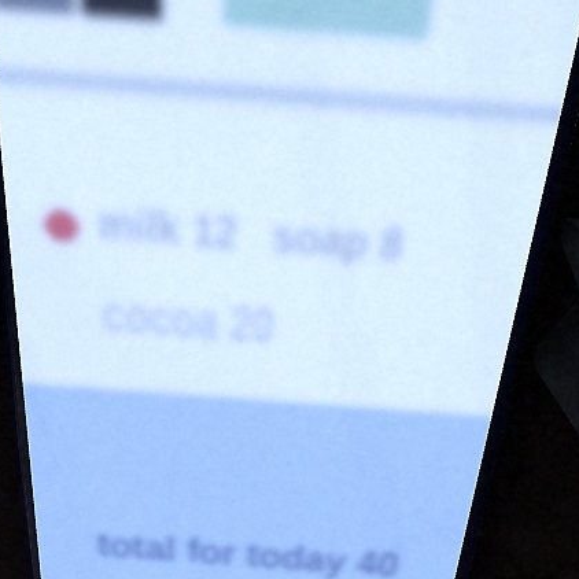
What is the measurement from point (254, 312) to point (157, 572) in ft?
0.166

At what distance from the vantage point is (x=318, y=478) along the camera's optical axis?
0.109m

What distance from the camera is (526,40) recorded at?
8.2 cm

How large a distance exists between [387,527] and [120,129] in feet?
0.235

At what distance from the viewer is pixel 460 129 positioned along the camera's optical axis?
0.086 m

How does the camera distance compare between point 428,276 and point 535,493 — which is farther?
point 535,493

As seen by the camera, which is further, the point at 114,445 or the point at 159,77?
the point at 114,445

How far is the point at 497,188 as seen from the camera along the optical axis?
8.9 centimetres

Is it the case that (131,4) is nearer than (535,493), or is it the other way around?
(131,4)

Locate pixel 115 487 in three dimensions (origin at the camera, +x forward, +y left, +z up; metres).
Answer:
(0.110, 0.027, -0.030)

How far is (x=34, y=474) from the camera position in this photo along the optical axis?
0.109 meters

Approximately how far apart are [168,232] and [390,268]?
0.029 metres

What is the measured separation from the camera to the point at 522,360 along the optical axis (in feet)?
0.362

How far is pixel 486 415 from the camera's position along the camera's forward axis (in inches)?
4.08

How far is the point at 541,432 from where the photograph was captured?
0.116m

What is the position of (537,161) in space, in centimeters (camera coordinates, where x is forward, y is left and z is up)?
(8.8, -3.0, 1.6)

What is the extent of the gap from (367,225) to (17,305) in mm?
48

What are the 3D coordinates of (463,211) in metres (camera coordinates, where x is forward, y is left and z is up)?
(0.091, -0.022, 0.010)

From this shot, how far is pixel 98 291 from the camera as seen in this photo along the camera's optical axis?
96mm

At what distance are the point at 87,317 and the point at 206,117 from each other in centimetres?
3.2

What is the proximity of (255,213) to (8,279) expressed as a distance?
0.113ft
